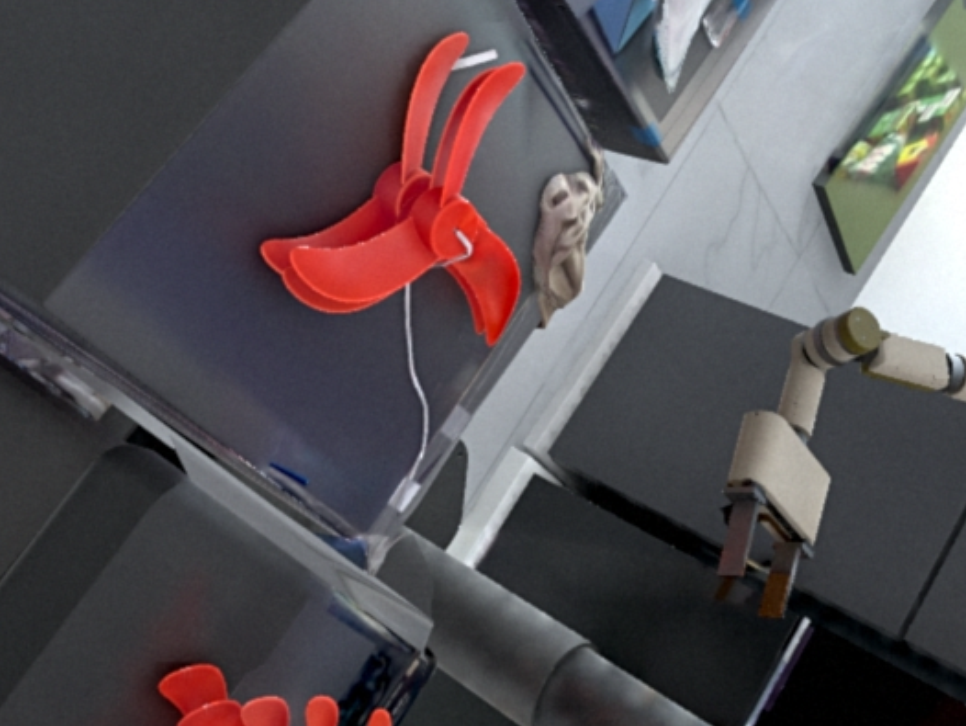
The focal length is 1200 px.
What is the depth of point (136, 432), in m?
2.014
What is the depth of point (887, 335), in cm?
134.5
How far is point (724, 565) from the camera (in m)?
1.215
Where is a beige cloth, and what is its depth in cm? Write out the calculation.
Position in the image: (562, 267)
Opposite edges: (542, 328), (587, 137)
Span in the image = sqrt((587 - 542)**2 + (328 - 137)**2) = 196 px
Real span ~ 25.8 cm
Depth = focal length * real span / span in the image = 1200 * 25.8 / 196 = 158.0 cm
